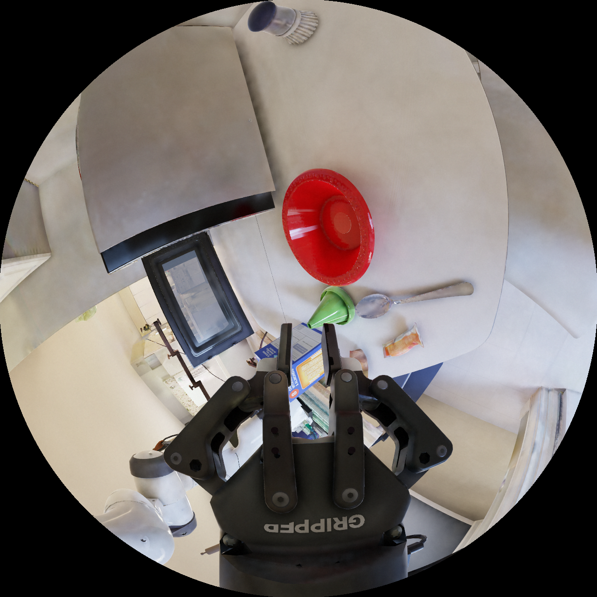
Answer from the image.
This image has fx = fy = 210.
How far from the camera would you say the red bowl at (318, 217) is, in centimeters? Roughly is fine. Say it as you would aloud.
Answer:
twenty-nine centimetres
Which lies at a shorter distance from the camera: the silver spoon at (376, 307) or the point at (377, 154)?
Answer:
the point at (377, 154)
Find the distance between the packet at (400, 343) and the camera. Report lengths in centimeters. Roughly is fine. Say it as you would aloud.
Answer:
twenty-six centimetres
Say the depth of the green cone funnel at (338, 311). Report lengths in centimeters. Roughly is fine. Say it as you would aloud.
Answer:
thirty-two centimetres
